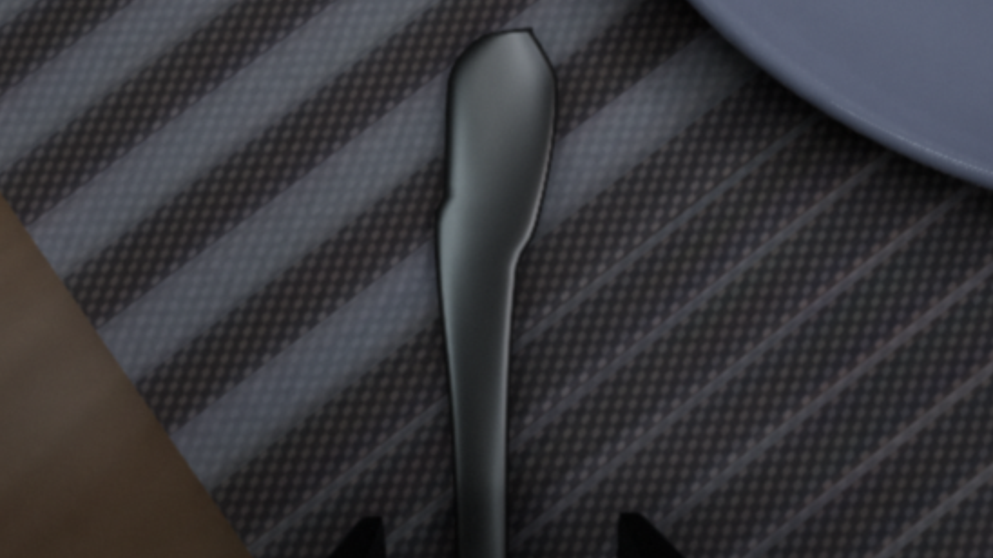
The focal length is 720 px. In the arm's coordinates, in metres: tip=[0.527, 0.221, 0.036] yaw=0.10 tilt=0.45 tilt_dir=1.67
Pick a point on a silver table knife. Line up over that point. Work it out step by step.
Silver table knife: at (491, 78)
Going straight down, the gripper lands at: (499, 518)
Offset right in the image ≈ 0.001 m
Offset up in the image ≈ 0.073 m
Image right, in the arm's axes = (cos(yaw), sin(yaw)) = (cos(0.10), sin(0.10)) = (0.995, 0.100)
Image up, in the arm's axes = (-sin(yaw), cos(yaw)) = (-0.100, 0.995)
Move = offset right × image right + offset up × image up = 0.001 × (0.995, 0.100) + 0.073 × (-0.100, 0.995) = (-0.006, 0.073) m
New position = tip + move = (0.527, 0.221) + (-0.006, 0.073) = (0.521, 0.294) m
Distance to move = √((-0.006)² + 0.073²) = 0.073 m
Lined up already (within 0.02 m)? 0.073 ≥ 0.02, so no
